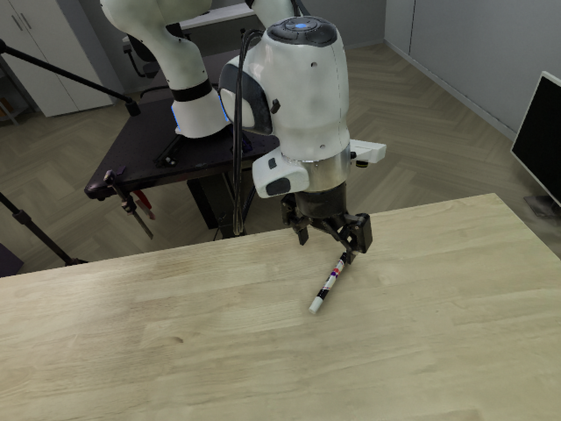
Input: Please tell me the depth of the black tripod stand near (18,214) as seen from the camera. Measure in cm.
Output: 95.3 cm
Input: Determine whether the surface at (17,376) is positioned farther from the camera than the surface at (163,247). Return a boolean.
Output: false
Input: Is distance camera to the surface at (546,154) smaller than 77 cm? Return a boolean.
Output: false
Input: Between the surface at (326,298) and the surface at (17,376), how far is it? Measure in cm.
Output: 57.7 cm
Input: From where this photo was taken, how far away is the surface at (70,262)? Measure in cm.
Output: 112.7 cm
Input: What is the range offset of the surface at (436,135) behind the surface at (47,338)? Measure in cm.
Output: 152.1 cm
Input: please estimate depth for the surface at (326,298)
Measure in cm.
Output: 55.1 cm
